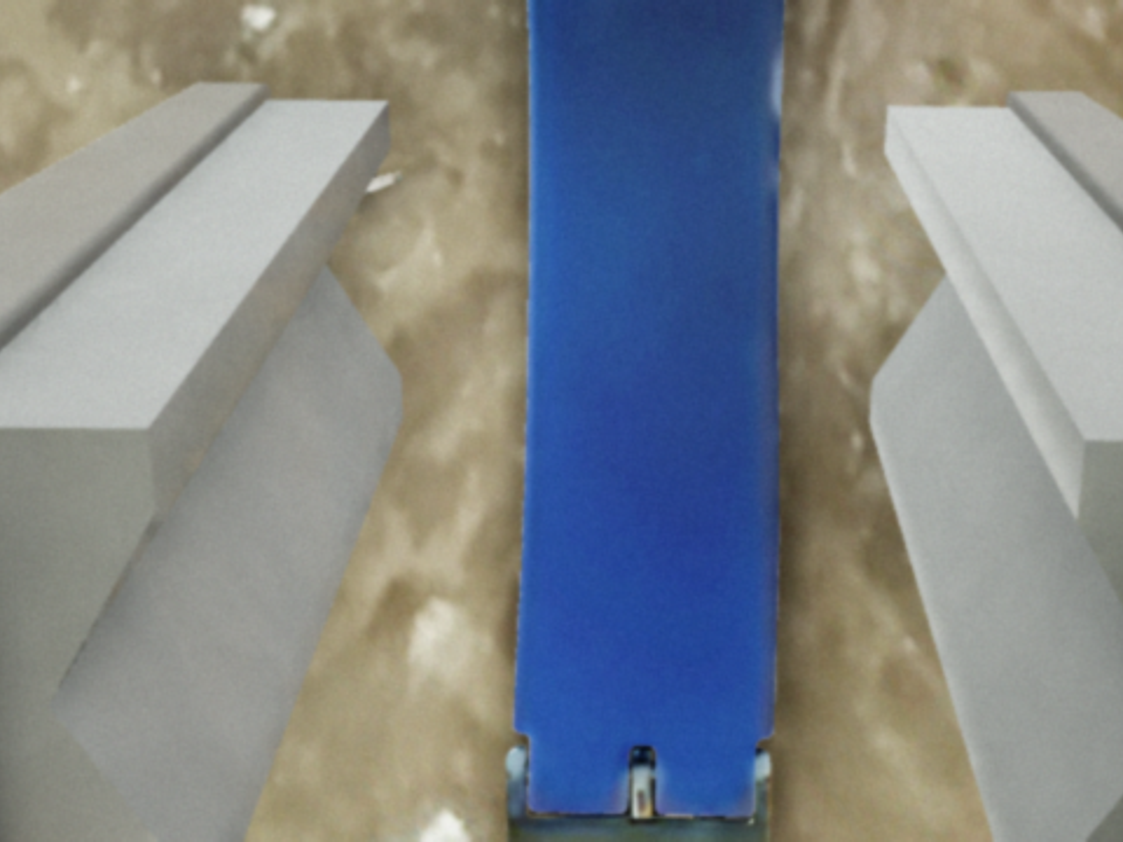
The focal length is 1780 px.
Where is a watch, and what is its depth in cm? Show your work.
Position in the image: (651, 218)
Endpoints: (526, 417), (778, 424)
Apparent size = sqrt((778 - 526)**2 + (424 - 417)**2) = 252 px
True size ~ 1.7 cm
Depth = focal length * true size / apparent size = 1780 * 1.7 / 252 = 12.0 cm
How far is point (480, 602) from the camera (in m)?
0.124
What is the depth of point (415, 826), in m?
0.121
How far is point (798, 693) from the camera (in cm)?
12.3
